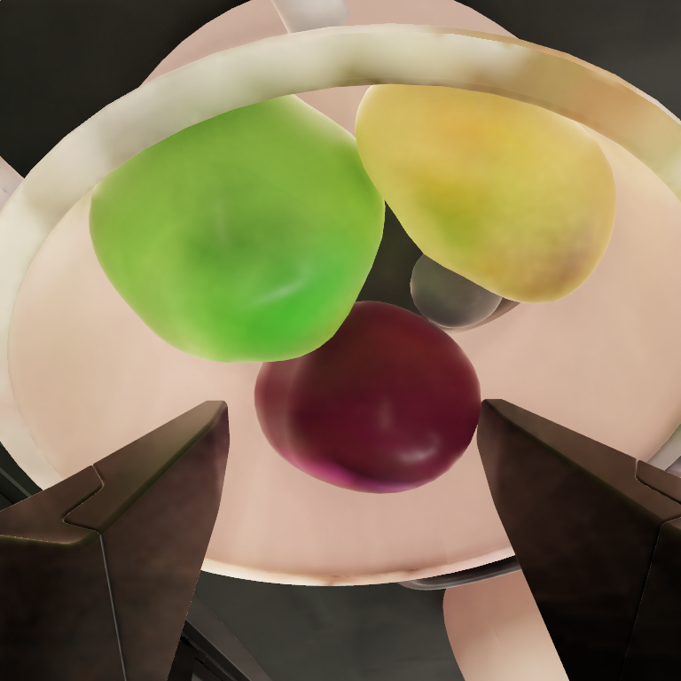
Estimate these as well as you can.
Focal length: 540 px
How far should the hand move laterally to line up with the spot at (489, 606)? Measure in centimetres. Probably 6.0 centimetres to the right.
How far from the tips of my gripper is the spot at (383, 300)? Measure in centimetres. The fingertips are 2.9 centimetres from the spot at (383, 300).
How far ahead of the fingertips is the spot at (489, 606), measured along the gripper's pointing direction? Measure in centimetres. 6.7 centimetres.
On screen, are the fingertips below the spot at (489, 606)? No.
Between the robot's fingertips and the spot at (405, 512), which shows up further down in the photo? The spot at (405, 512) is further down in the photo.
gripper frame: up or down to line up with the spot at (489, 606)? For pointing at the spot at (489, 606), the required vertical shift in the gripper frame is down.
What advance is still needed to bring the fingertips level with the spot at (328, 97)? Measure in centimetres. 1.4 centimetres or so.
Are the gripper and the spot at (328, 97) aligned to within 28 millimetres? no
